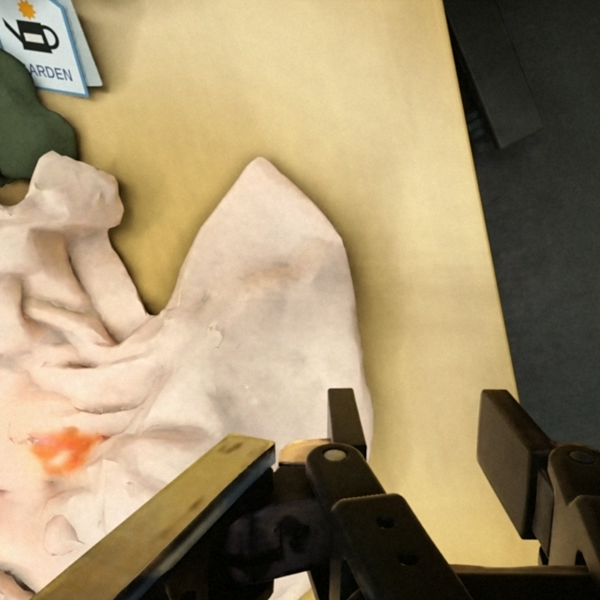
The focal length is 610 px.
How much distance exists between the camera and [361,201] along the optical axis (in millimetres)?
247

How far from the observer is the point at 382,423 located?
10.59 inches

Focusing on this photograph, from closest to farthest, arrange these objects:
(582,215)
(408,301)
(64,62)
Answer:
(64,62)
(408,301)
(582,215)

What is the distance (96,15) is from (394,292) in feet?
0.523

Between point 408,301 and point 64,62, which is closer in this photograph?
point 64,62

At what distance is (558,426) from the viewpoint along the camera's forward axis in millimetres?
1081

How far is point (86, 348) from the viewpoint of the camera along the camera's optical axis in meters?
0.240

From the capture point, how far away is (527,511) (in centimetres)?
13.3

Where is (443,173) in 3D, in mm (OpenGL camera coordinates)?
(58, 51, -245)

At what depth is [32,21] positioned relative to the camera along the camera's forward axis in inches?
8.49

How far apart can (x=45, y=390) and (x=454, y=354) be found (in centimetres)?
17.0

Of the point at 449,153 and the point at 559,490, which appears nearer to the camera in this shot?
the point at 559,490

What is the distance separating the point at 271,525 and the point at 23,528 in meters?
0.163

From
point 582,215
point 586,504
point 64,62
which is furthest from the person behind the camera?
point 582,215

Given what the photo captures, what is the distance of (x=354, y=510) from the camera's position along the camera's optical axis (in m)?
0.095

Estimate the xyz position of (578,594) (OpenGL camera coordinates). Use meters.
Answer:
(0.039, -0.042, -0.086)

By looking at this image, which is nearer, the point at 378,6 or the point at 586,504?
the point at 586,504

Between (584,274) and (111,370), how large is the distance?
96.3 centimetres

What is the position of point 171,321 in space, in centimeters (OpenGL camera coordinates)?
(-4.8, -0.8, -22.8)

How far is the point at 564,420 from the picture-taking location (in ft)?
3.539

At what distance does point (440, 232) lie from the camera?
0.820ft

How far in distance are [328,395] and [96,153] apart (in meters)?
0.147

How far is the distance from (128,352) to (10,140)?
0.297 ft
